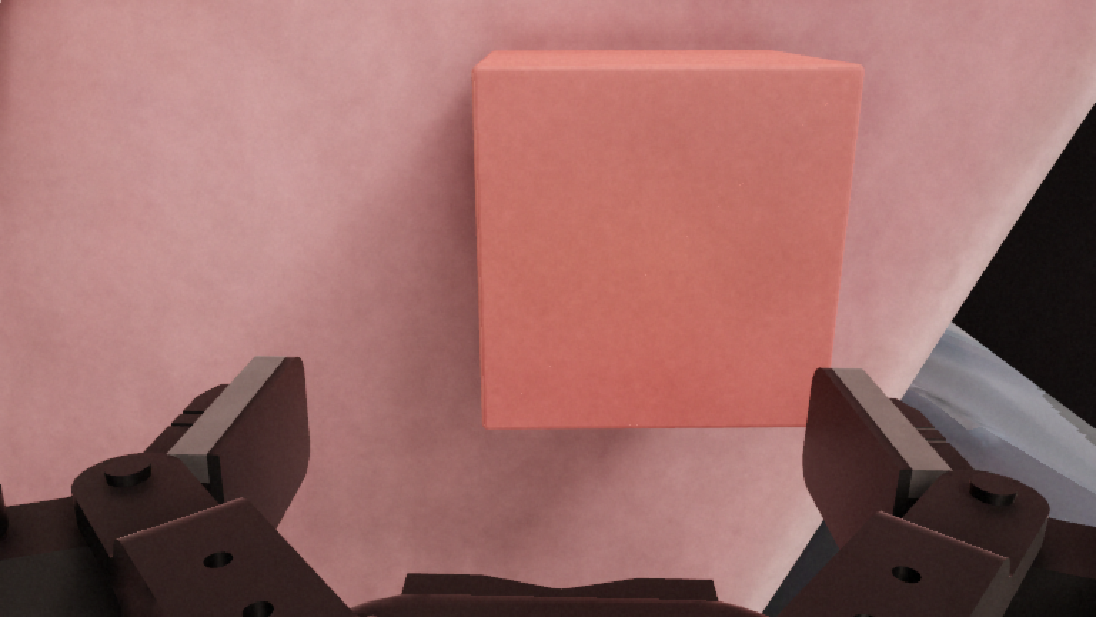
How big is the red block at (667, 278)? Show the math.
Real span ≈ 7.5 cm
Opposite edges: (667, 50), (667, 428)
Span in pixels = 428 − 50 = 378 px
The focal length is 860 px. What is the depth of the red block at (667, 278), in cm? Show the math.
Depth = focal length × real span ÷ span in pixels = 860 × 7.5 ÷ 378 = 17.1 cm
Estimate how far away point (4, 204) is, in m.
0.23
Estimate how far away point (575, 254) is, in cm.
16.6
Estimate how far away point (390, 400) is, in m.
0.25
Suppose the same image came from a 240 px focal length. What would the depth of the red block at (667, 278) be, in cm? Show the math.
Depth = focal length × real span ÷ span in pixels = 240 × 7.5 ÷ 378 = 4.8 cm
